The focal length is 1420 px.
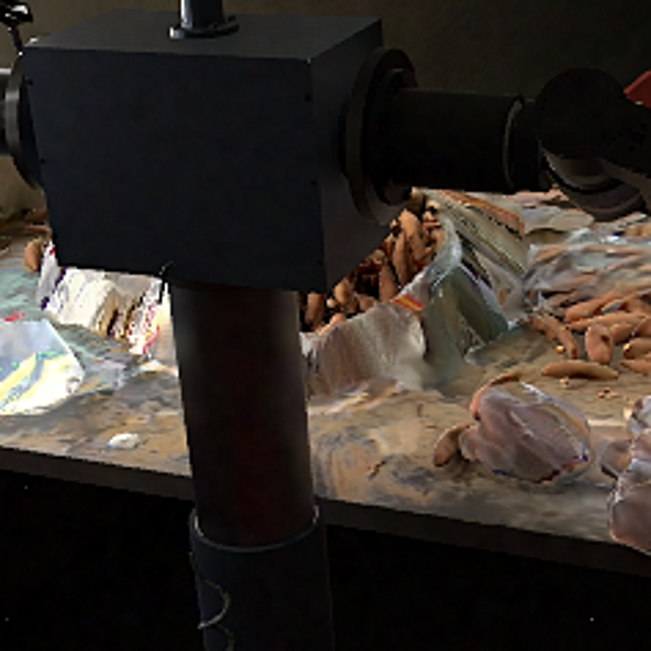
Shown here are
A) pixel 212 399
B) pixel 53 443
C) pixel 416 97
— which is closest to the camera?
pixel 416 97

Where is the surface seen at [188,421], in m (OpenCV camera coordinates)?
(-0.149, 0.105, 1.555)

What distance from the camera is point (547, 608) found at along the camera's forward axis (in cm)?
285.4

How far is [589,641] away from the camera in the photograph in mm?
2741

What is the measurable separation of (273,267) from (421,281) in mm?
795

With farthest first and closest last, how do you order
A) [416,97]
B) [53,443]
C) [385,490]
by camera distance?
1. [53,443]
2. [385,490]
3. [416,97]

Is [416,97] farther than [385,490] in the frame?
No

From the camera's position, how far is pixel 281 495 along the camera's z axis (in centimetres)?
156.2

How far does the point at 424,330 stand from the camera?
2.114m

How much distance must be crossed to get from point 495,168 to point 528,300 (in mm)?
1015

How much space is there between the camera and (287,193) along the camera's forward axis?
53.17 inches

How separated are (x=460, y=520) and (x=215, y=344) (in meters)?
0.428

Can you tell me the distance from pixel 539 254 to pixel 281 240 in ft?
3.458

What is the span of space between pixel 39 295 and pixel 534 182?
1.327m

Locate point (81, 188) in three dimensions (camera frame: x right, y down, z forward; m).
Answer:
(-0.242, -0.136, 1.442)

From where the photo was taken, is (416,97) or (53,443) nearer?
(416,97)

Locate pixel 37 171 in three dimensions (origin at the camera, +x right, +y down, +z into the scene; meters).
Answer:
(-0.295, -0.156, 1.490)

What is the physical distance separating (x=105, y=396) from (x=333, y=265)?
0.812 m

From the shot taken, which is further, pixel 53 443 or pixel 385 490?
pixel 53 443

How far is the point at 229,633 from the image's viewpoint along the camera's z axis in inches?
62.39

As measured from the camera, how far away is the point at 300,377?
154.8 centimetres

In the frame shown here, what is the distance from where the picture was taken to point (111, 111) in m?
1.392

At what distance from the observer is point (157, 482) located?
189.7 cm
